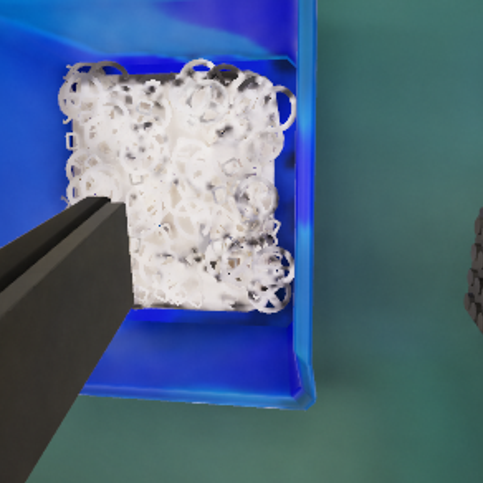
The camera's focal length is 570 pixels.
- the white ring at (x=217, y=108) separation from fingertips: 0.113m
- L/R of the surface at (x=17, y=14) w.r.t. gripper: left
- lateral move to align with the surface at (x=394, y=63): right: 0.036m
- lateral and vertical TCP move to the surface at (x=43, y=128): left: 0.094m / up: 0.008m
- remaining stroke from fingertips to the surface at (x=394, y=63): 0.114m
- fingertips to the surface at (x=43, y=128) along approach axis: 0.109m
- Gripper-view vertical move to the surface at (x=394, y=63): up
